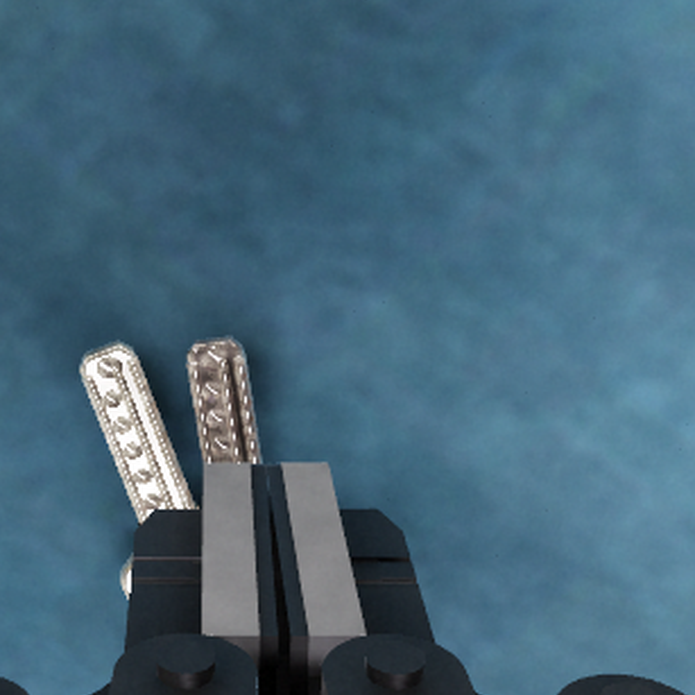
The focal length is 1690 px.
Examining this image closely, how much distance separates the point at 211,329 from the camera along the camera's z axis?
20.0 cm

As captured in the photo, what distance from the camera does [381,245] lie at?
19.8 centimetres

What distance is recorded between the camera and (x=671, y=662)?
22.6 cm

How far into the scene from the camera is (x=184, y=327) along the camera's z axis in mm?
200

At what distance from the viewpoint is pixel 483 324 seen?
204 mm

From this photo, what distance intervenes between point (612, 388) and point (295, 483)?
0.05 m

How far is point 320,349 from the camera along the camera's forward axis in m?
0.20

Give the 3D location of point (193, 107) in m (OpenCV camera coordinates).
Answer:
(-0.017, -0.027, 0.189)

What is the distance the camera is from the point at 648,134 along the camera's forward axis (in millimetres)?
197

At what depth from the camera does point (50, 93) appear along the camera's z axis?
187mm

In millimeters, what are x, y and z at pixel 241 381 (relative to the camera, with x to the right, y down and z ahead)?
(-13, 4, 200)

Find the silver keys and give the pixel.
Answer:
[157,481]
